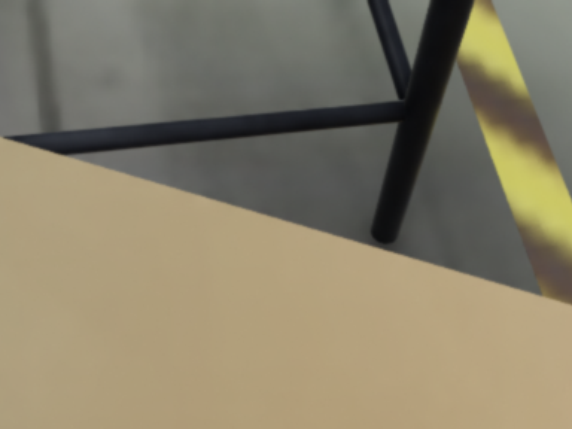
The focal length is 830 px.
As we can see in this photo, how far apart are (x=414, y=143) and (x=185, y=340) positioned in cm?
32.0

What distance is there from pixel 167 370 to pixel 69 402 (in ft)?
0.064

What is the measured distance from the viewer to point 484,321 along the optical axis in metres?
0.198

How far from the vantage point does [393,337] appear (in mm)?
182

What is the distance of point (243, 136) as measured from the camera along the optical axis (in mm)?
422

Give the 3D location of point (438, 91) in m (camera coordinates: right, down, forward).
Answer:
(0.077, -0.062, 0.420)

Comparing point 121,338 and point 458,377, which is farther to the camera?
point 458,377

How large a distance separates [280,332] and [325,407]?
0.017 meters

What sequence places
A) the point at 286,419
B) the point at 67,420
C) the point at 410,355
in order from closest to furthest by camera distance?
the point at 67,420, the point at 286,419, the point at 410,355

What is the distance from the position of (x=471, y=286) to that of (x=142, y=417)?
0.091 meters

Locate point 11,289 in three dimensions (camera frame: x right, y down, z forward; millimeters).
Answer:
(-48, 13, 143)

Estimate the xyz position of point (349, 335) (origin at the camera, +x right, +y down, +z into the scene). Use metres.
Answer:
(0.013, 0.026, 0.176)

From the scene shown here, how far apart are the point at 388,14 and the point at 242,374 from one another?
1.138ft

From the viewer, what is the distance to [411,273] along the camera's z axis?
19.2 cm

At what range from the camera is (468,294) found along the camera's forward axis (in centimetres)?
19.9

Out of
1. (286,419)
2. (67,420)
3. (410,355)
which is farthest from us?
(410,355)

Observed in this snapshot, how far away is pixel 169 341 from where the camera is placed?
0.154 m

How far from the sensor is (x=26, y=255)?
14.7 centimetres

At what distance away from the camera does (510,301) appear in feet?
0.673

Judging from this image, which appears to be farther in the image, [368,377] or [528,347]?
[528,347]

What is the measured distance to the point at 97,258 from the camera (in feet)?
0.505

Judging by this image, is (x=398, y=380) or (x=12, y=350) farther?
(x=398, y=380)
